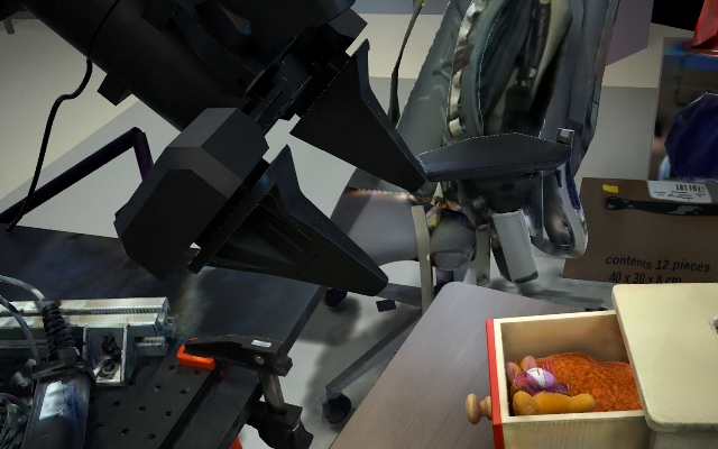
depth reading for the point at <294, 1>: 288 mm
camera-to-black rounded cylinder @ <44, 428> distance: 565 mm
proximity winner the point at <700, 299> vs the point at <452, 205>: the point at <700, 299>
